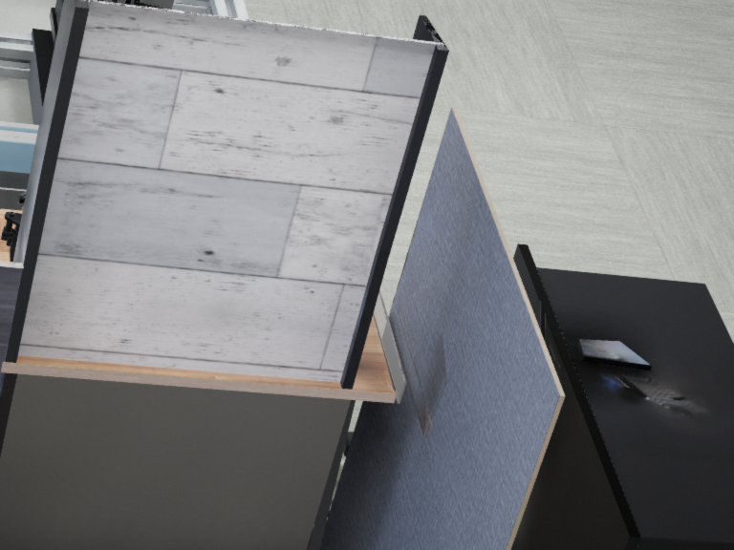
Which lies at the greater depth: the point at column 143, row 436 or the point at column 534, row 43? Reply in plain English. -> Looks like the point at column 534, row 43.
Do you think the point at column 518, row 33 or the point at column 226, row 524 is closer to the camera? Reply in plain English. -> The point at column 226, row 524 is nearer the lens.
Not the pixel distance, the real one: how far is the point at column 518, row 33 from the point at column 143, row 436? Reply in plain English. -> It comes to 2.01 meters.
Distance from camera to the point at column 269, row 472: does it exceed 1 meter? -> yes
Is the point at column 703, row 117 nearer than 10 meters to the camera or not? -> yes
